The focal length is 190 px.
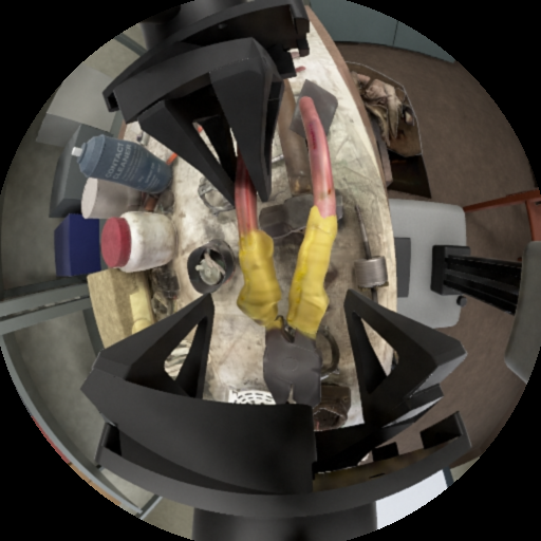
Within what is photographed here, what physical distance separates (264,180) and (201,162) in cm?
3.5

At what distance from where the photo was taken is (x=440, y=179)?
58.1cm

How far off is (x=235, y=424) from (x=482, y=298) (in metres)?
0.524

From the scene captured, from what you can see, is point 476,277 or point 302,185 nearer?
point 302,185

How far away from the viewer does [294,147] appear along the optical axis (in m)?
0.215

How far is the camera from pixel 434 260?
47.7 centimetres

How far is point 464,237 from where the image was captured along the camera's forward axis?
0.444 meters

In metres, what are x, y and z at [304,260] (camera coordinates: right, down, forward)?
(0.020, -0.006, 0.109)

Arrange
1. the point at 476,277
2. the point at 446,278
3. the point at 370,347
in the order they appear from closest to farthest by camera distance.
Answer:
1. the point at 370,347
2. the point at 476,277
3. the point at 446,278

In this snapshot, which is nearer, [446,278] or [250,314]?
[250,314]

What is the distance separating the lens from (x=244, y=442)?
0.095ft

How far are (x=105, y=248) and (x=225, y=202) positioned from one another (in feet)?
0.708

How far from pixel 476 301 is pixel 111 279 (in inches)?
54.00

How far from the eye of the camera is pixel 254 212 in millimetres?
106

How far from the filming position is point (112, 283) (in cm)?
25.0

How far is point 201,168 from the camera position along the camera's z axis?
0.086m

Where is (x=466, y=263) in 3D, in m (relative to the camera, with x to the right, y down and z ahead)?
(0.492, -0.017, 0.307)

